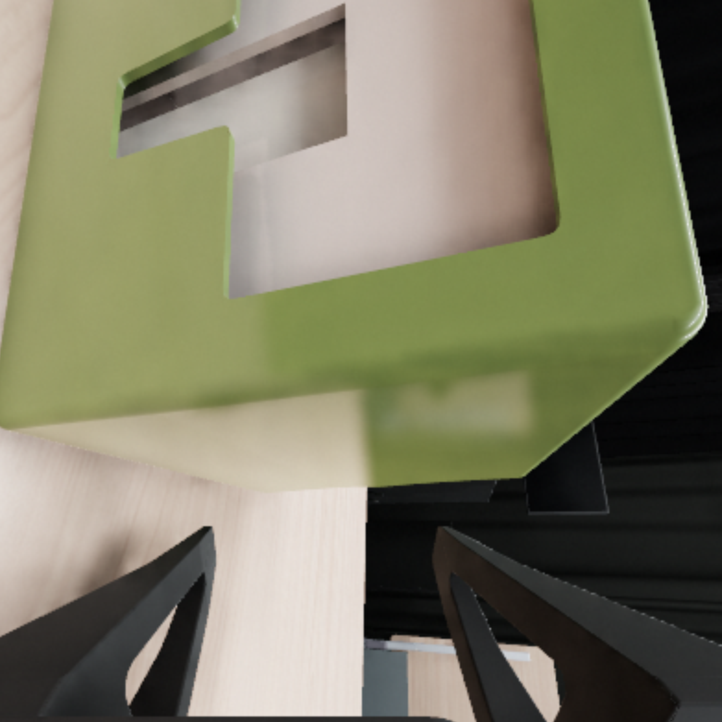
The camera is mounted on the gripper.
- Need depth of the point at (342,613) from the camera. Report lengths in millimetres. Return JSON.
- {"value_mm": 327}
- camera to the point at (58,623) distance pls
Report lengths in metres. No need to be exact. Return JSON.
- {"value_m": 0.05}
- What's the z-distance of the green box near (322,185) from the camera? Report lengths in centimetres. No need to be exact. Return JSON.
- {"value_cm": 9}
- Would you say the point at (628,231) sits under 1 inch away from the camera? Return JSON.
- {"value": false}
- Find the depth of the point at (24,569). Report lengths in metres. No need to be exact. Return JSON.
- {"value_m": 0.08}
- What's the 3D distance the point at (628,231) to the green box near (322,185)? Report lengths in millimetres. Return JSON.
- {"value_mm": 52}
